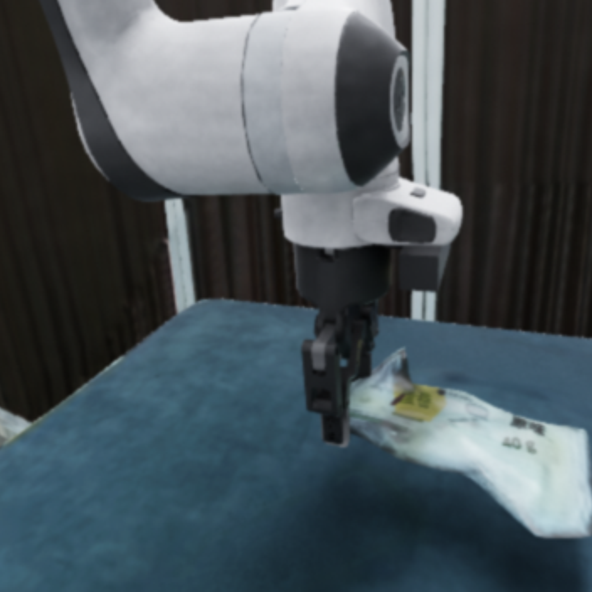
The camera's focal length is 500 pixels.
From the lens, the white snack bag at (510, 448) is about 37.5 cm away.
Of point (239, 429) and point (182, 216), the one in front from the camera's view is point (239, 429).
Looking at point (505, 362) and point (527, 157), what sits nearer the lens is point (505, 362).
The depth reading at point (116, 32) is 22.9 cm.
